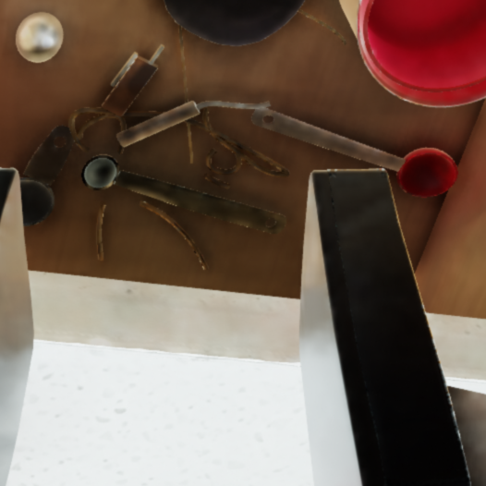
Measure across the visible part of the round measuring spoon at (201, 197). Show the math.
Actual size ≈ 10.1 cm
Endpoints: (83, 168), (286, 218)
Size in pixels = √((286 − 83)² + (218 − 168)²) = 209 px
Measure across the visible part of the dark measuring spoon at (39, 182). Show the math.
Actual size ≈ 4.9 cm
Endpoints: (26, 226), (57, 125)
Size in pixels = √((57 − 26)² + (226 − 125)²) = 106 px
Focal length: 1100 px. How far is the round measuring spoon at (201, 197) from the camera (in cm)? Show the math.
Distance from the camera = focal length × actual size ÷ size in pixels = 1100 × 10.1 ÷ 209 = 53.2 cm
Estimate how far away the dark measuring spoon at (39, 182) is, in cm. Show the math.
Distance from the camera = focal length × actual size ÷ size in pixels = 1100 × 4.9 ÷ 106 = 50.8 cm
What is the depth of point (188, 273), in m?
0.531
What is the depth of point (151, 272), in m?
0.527
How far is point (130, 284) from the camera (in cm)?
37.4
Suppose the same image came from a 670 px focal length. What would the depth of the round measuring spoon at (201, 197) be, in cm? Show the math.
Distance from the camera = focal length × actual size ÷ size in pixels = 670 × 10.1 ÷ 209 = 32.4 cm
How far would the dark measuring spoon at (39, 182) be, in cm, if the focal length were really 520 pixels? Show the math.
Distance from the camera = focal length × actual size ÷ size in pixels = 520 × 4.9 ÷ 106 = 24.0 cm
